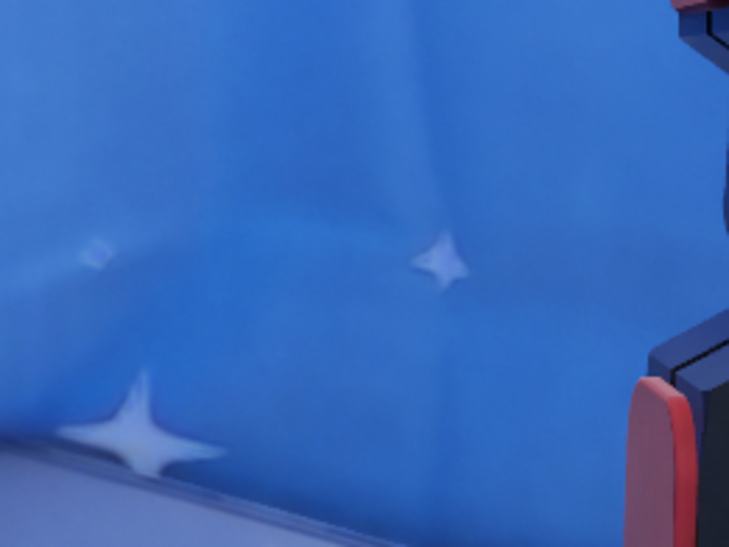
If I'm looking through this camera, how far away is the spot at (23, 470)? It's roughly 86.2 centimeters from the lens.
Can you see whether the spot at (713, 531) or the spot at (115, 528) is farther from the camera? The spot at (115, 528), by depth.
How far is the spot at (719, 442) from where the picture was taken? Its depth is about 23.5 centimeters.
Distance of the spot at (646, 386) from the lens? Maybe 25.7 centimeters.
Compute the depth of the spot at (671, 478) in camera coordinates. 24.0 centimeters, roughly.
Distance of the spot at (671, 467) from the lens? Maybe 24.0 centimeters.
